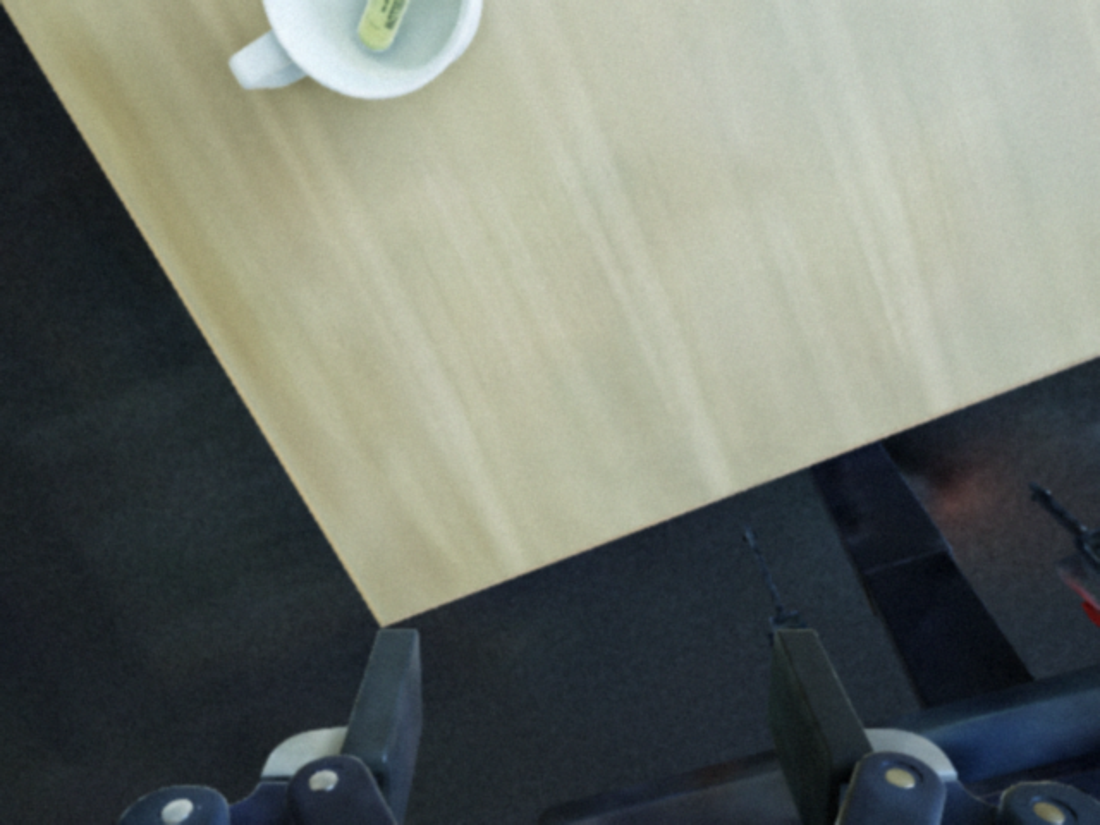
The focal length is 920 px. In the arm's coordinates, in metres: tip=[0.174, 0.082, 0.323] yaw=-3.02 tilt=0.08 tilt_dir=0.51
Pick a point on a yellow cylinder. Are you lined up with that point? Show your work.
Yellow cylinder: at (384, 30)
Spot straight below the gripper: (615, 271)
Gap right in the image ≈ -0.119 m
Gap up in the image ≈ 0.125 m
Image right, in the arm's axes = (cos(yaw), sin(yaw)) = (cos(-3.02), sin(-3.02)) = (-0.993, -0.121)
Image up, in the arm's axes = (-sin(yaw), cos(yaw)) = (0.121, -0.993)
Move = gap right · image right + gap up · image up = -0.119 · (-0.993, -0.121) + 0.125 · (0.121, -0.993) = (0.133, -0.110) m
New position = tip + move = (0.174, 0.082) + (0.133, -0.110) = (0.307, -0.028) m
Length of the move = √(0.133² + (-0.110)²) = 0.173 m
Lined up (within 0.02 m)? 0.173 ≥ 0.02, so no
